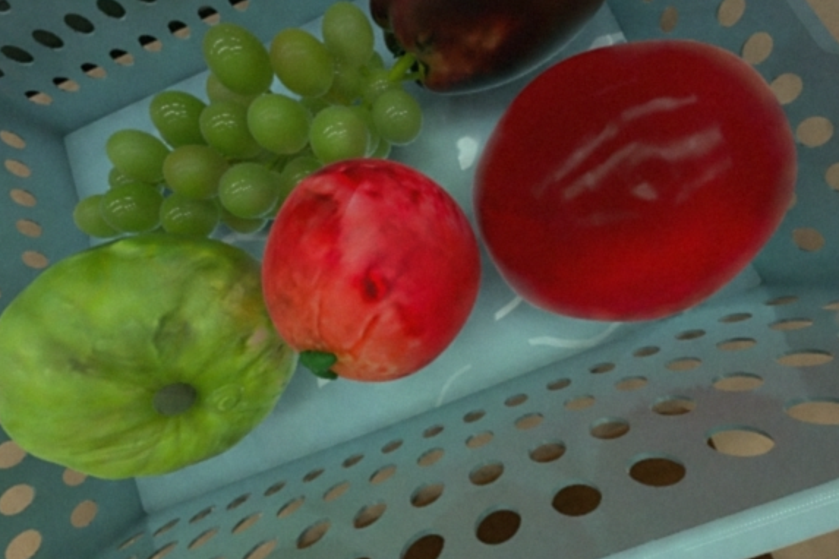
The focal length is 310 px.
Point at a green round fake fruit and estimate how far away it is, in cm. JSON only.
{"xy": [205, 370], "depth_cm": 8.3}
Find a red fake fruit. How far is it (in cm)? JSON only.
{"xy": [664, 221], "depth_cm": 6.0}
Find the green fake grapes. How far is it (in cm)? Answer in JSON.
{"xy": [249, 141], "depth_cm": 10.3}
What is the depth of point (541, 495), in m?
0.059
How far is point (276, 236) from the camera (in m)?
0.077
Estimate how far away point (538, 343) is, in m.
0.123
